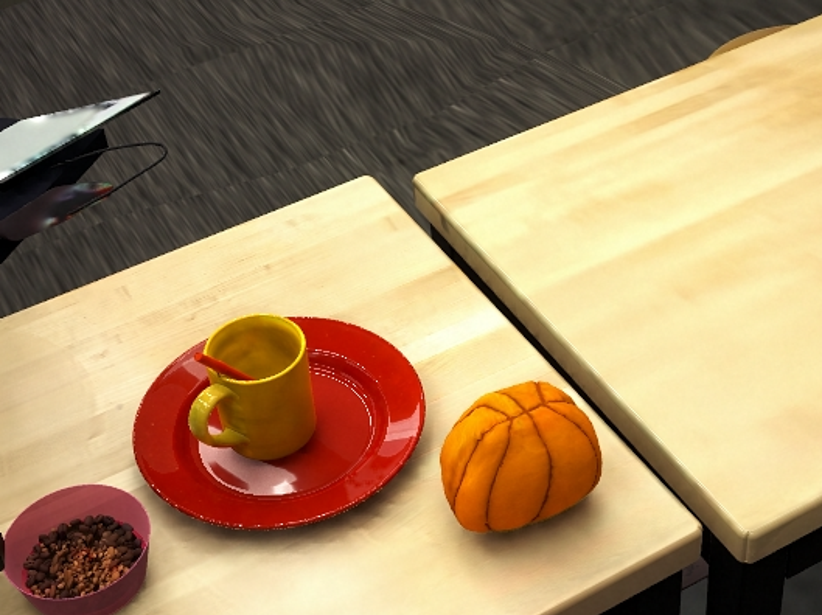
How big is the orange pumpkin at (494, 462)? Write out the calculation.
Actual size ≈ 13.3 cm
Edge pixels: (439, 481), (594, 430)
Size in the image = √((594 - 439)² + (481 - 430)²) = 163 px
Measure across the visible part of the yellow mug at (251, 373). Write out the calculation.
Actual size ≈ 12.7 cm
Edge pixels: (251, 313), (251, 459)
Size in the image = 459 - 313 = 146 px
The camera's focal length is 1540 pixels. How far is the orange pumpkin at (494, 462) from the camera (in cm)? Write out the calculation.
Depth = focal length · actual size / size in the image = 1540 · 13.3 / 163 = 125.7 cm
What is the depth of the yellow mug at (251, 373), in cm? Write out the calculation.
Depth = focal length · actual size / size in the image = 1540 · 12.7 / 146 = 134.0 cm
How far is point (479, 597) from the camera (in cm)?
124.6
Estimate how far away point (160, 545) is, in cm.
130.0
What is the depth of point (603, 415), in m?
1.482
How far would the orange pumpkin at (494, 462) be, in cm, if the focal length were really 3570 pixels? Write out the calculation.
Depth = focal length · actual size / size in the image = 3570 · 13.3 / 163 = 291.3 cm
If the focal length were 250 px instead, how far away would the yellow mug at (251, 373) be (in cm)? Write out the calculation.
Depth = focal length · actual size / size in the image = 250 · 12.7 / 146 = 21.7 cm
